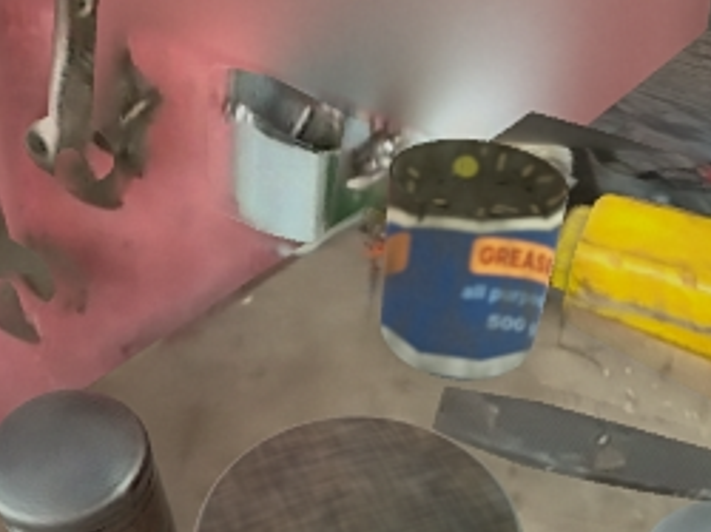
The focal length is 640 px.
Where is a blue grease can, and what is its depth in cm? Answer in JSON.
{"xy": [464, 311], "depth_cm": 28.6}
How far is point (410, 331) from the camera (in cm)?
30.8
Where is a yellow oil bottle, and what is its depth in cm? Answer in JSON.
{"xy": [652, 302], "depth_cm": 31.4}
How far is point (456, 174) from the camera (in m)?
0.337
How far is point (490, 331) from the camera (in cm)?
29.2
